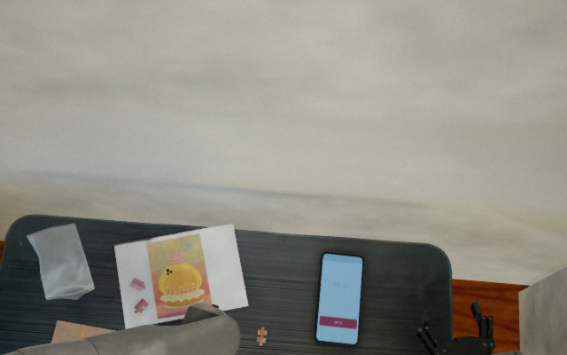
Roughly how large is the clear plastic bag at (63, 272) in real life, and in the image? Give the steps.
True span ≈ 13.5 cm
Endpoints: (50, 227), (71, 298)
Apparent span = √((71 - 50)² + (298 - 227)²) = 74 px
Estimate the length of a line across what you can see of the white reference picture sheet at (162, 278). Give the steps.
True span ≈ 21.4 cm
Endpoints: (119, 286), (240, 264)
Apparent span = √((240 - 119)² + (286 - 264)²) = 123 px
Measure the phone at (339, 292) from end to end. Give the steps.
True span ≈ 16.4 cm
Endpoints: (335, 346), (343, 253)
Apparent span = √((343 - 335)² + (346 - 253)²) = 93 px
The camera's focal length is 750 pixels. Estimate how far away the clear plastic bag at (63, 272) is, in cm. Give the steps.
Distance = focal length · true span / apparent span = 750 · 13.5 / 74 = 136.8 cm
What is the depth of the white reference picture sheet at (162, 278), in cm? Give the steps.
Distance = focal length · true span / apparent span = 750 · 21.4 / 123 = 130.5 cm
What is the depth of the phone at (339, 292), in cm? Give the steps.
Distance = focal length · true span / apparent span = 750 · 16.4 / 93 = 132.3 cm
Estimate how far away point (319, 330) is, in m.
1.303
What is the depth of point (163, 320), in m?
1.298
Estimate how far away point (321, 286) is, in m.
1.328
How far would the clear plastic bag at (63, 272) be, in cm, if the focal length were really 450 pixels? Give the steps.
Distance = focal length · true span / apparent span = 450 · 13.5 / 74 = 82.1 cm
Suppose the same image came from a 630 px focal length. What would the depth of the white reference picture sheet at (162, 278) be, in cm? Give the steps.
Distance = focal length · true span / apparent span = 630 · 21.4 / 123 = 109.6 cm
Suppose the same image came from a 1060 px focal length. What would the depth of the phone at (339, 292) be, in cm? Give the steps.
Distance = focal length · true span / apparent span = 1060 · 16.4 / 93 = 186.9 cm
